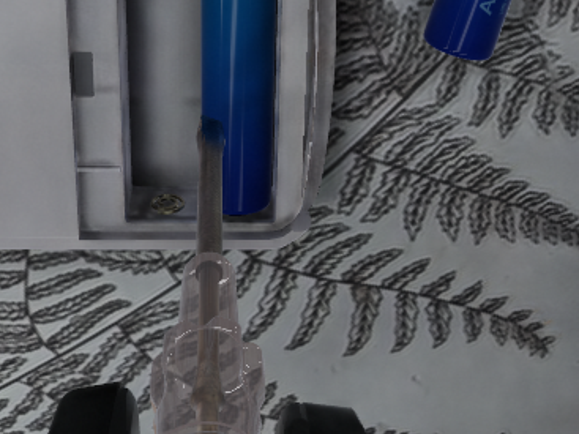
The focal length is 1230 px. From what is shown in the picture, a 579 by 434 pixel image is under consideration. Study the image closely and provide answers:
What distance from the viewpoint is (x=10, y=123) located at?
0.546 feet

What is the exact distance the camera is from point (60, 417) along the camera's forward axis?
89 mm

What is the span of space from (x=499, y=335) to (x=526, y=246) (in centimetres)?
1.7

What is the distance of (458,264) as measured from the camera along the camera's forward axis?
201 millimetres

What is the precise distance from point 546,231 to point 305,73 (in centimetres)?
5.5

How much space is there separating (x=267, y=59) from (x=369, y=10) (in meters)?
0.021

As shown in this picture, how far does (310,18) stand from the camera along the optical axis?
170 millimetres

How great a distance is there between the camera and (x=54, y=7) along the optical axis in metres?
0.159

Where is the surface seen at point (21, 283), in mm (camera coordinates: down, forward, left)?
(11, 199, 44)

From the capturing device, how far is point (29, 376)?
0.207m

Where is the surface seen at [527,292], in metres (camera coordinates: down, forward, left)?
(0.013, 0.205, -0.039)

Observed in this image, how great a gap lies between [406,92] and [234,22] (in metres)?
0.035

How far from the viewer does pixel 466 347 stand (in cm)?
20.9

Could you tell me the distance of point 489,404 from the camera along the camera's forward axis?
0.704 feet

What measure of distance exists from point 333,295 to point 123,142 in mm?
49

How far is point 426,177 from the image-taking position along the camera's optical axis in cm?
19.4

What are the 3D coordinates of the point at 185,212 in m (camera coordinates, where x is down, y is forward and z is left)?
(-0.001, 0.180, 0.015)

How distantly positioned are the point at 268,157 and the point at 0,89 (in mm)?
39
